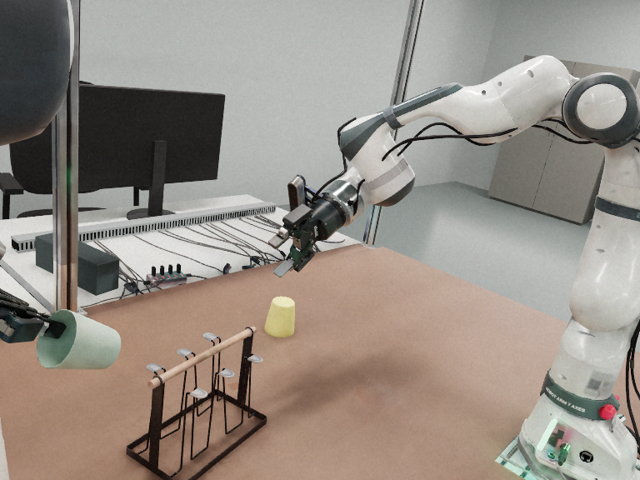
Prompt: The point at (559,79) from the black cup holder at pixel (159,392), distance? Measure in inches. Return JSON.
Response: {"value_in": 32.4}

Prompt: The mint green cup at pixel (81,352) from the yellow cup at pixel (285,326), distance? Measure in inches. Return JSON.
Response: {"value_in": 27.6}

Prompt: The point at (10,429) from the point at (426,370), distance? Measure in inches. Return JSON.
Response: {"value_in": 34.6}

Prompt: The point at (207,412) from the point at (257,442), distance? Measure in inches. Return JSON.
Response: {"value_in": 4.9}

